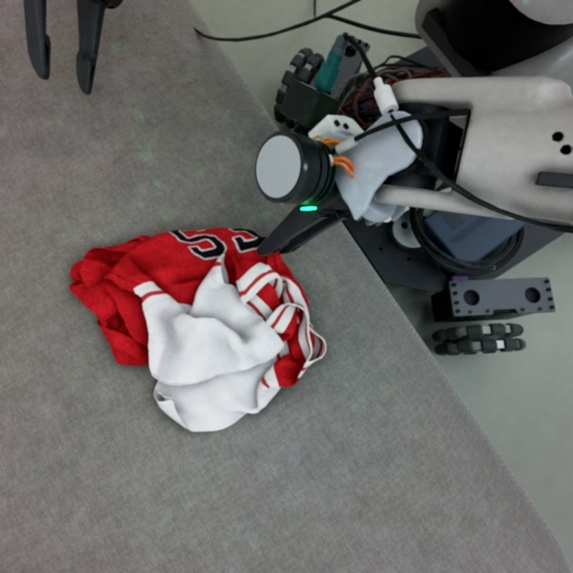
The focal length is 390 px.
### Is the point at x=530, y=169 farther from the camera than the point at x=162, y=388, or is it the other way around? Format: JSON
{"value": "point at x=162, y=388"}

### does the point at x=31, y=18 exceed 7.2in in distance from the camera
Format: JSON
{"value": true}

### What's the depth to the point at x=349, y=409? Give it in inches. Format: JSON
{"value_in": 14.8}

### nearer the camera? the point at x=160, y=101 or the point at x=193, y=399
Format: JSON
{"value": "point at x=193, y=399"}

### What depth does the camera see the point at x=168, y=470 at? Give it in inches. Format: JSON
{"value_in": 13.8}

